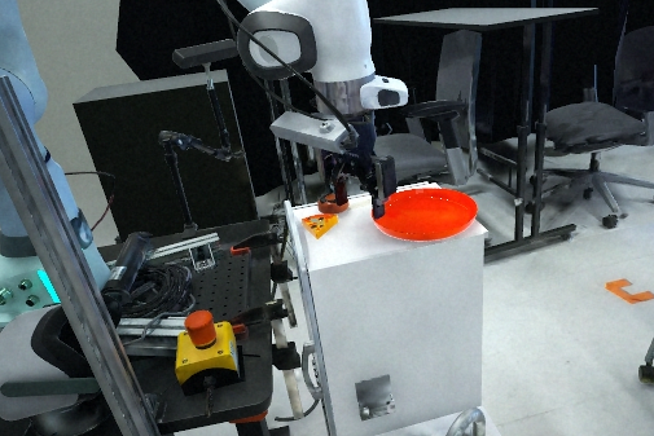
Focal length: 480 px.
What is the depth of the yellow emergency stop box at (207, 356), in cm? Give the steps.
Physical size ≈ 11.2 cm
Endpoints: (196, 311), (216, 388)
Size in the image = √((216 − 196)² + (388 − 311)²) = 80 px
Distance from the camera = focal length × physical size / size in the image = 480 × 11.2 / 80 = 67.2 cm
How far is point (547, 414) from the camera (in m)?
1.437
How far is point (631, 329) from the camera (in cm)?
172.8
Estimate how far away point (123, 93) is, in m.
2.027
